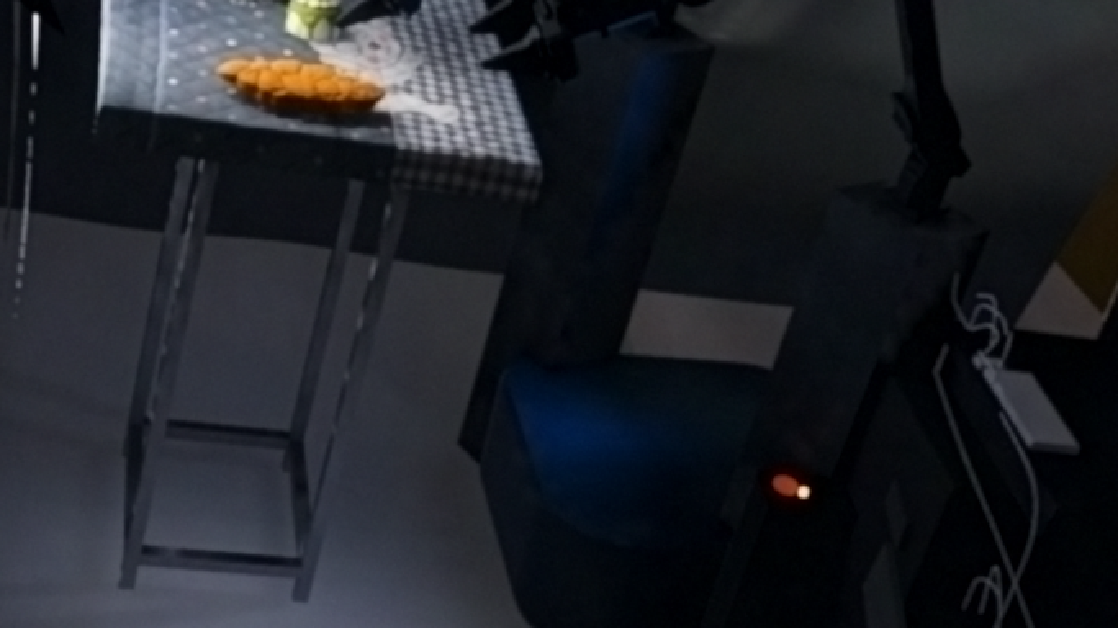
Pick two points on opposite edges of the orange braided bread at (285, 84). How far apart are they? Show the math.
True span ≈ 18.5 cm
Edge pixels: (218, 74), (381, 100)
Span in pixels = √((381 − 218)² + (100 − 74)²) = 165 px
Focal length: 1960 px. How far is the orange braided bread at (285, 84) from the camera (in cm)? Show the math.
Depth = focal length × true span / span in pixels = 1960 × 18.5 / 165 = 219.8 cm
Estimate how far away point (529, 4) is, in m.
2.240
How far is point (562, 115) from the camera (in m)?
2.763
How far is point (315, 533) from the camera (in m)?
2.569
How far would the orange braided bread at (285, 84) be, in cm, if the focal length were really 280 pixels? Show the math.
Depth = focal length × true span / span in pixels = 280 × 18.5 / 165 = 31.4 cm
